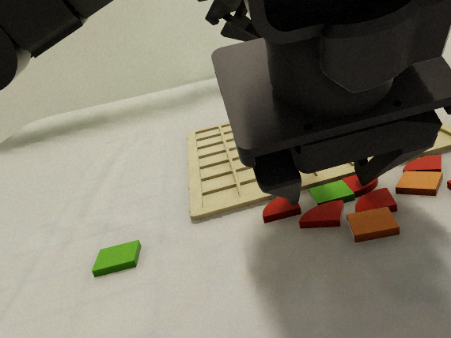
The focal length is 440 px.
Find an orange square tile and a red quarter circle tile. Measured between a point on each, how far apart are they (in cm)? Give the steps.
Orange square tile: at (377, 228), depth ≈ 23.7 cm
Red quarter circle tile: at (369, 202), depth ≈ 26.5 cm
Offset across the image ≈ 1.3 cm
Depth offset = 26.5 - 23.7 = 2.8 cm
Distance = √(offset across the image² + depth offset²) = √(1.3² + 2.8²) = 3.1 cm
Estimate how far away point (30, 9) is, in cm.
52.4
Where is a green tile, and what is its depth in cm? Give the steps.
Pixel: (344, 191)
Opposite edges: (312, 199), (350, 189)
Span in the image = √((350 - 312)² + (199 - 189)²) = 39 px
Physical span ≈ 2.6 cm
Distance from the camera = focal length × physical span / span in the image = 440 × 2.6 / 39 = 29.3 cm
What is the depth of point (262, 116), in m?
0.188
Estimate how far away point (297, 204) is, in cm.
28.0
